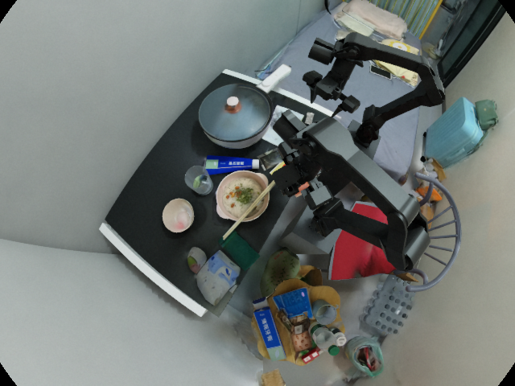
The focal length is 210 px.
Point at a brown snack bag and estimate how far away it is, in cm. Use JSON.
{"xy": [296, 330], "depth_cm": 66.9}
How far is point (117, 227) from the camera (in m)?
0.663
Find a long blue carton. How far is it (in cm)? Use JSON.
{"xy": [267, 321], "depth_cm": 66.3}
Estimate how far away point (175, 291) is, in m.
0.601
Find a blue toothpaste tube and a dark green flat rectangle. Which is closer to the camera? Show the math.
Blue toothpaste tube: pixel (229, 165), depth ≈ 69.6 cm
Dark green flat rectangle: pixel (246, 252), depth ≈ 63.2 cm
Comparison: 63.2 < 69.6
Closer: dark green flat rectangle
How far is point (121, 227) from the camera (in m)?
0.663
